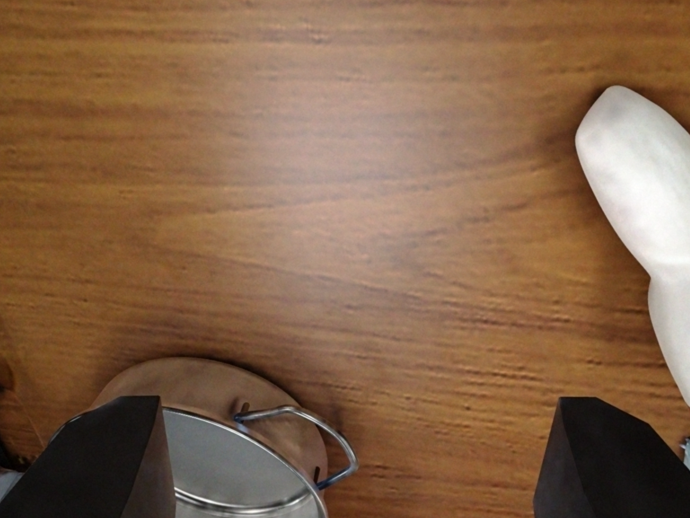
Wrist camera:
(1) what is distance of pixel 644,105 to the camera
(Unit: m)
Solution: 0.140 metres
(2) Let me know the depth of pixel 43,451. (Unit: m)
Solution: 0.080 metres
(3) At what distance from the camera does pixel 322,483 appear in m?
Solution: 0.214 metres
